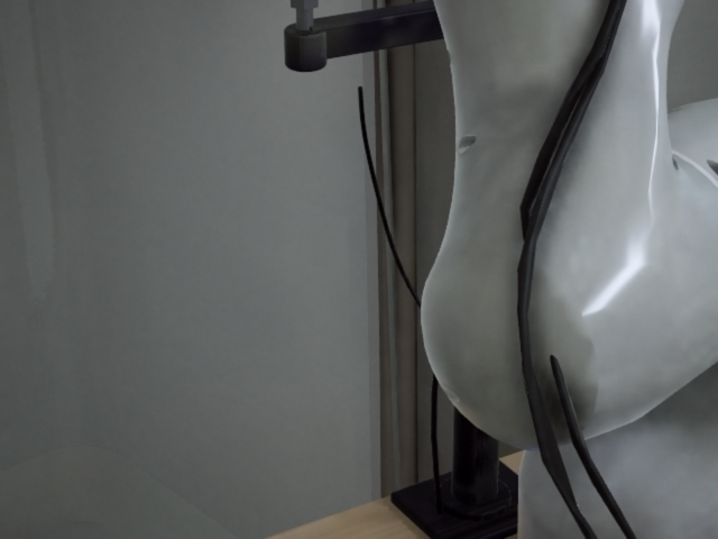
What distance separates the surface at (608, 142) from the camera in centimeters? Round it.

68 cm

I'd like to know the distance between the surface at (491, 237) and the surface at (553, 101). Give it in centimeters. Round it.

6 cm

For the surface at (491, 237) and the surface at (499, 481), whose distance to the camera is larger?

the surface at (499, 481)

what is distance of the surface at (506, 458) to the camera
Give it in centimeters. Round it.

130 cm

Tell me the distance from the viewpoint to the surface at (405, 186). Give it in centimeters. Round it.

185 cm

